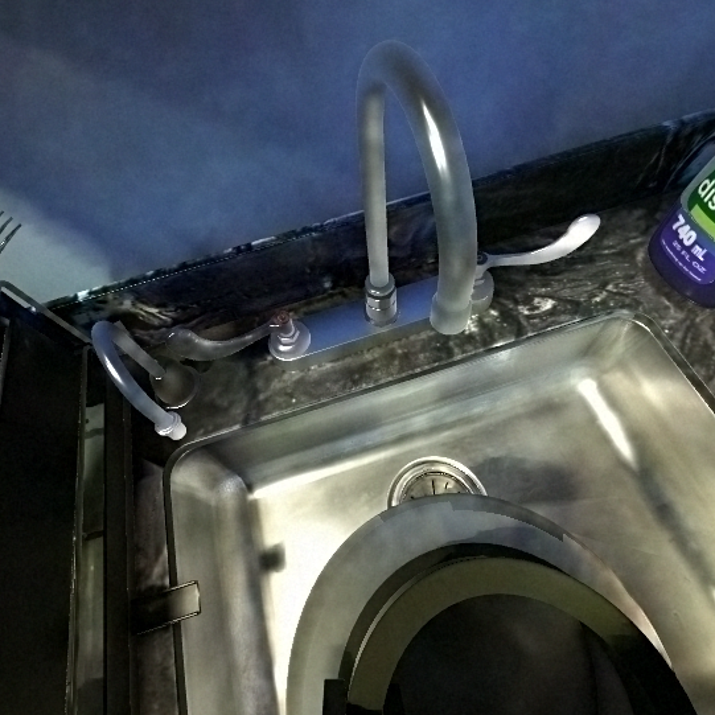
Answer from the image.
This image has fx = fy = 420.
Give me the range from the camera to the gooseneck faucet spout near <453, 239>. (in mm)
Around 182 mm.
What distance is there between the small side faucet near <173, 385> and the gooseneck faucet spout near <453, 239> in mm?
Around 339 mm.
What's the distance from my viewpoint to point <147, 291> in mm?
Around 407 mm.
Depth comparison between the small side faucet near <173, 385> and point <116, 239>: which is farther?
The small side faucet near <173, 385>.
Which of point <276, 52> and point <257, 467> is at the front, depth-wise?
Point <276, 52>.
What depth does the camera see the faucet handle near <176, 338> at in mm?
Around 354 mm.
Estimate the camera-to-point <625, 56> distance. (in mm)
Around 363 mm.
